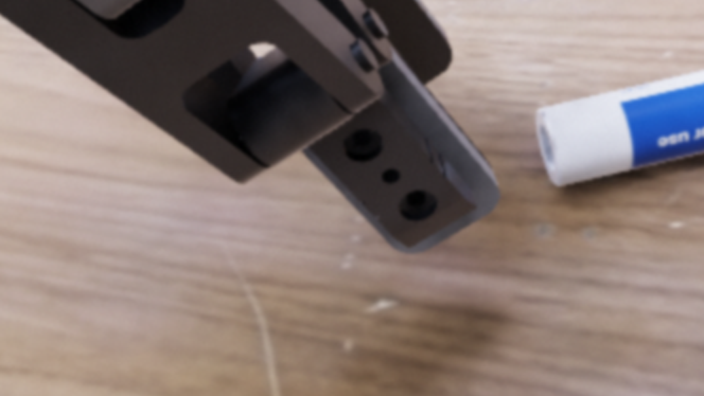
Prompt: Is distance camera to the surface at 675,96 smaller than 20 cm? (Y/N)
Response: N.

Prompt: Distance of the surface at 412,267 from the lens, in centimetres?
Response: Roughly 25.0 cm.

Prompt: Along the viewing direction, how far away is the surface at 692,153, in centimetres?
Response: Roughly 25.6 cm.

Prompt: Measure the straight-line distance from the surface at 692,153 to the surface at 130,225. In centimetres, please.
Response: Roughly 13.4 cm.

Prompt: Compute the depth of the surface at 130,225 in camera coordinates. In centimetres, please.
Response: Roughly 28.0 cm.

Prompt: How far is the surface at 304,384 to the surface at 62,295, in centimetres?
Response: Roughly 6.9 cm.

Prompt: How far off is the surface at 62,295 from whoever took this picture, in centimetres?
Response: Roughly 26.4 cm.

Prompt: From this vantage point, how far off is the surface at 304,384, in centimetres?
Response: Roughly 22.9 cm.

